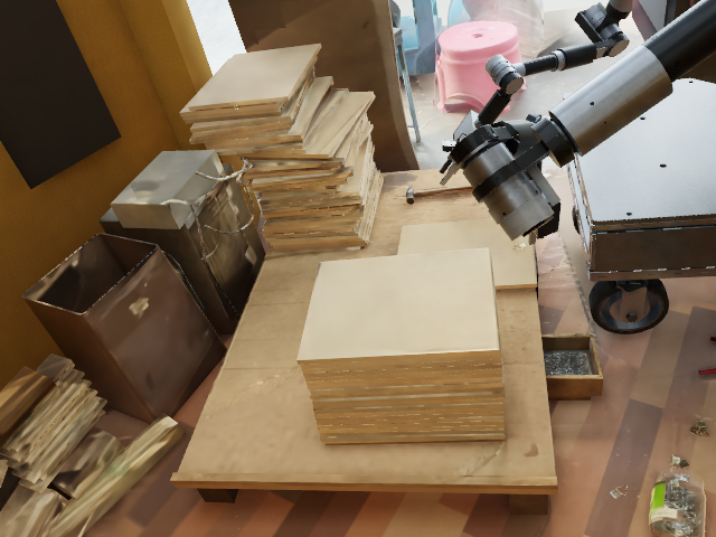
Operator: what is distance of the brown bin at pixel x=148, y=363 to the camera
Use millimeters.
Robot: I'd estimate 1305 millimetres.
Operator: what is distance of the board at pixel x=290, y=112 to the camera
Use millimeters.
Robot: I'd estimate 1391 millimetres.
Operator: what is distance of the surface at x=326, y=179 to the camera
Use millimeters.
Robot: I'd estimate 1426 millimetres.
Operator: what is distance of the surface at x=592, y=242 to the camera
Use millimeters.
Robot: I'd estimate 1075 millimetres.
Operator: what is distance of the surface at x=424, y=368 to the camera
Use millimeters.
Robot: I'd estimate 958 millimetres.
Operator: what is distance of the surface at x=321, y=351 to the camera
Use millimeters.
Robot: I'd estimate 981 millimetres.
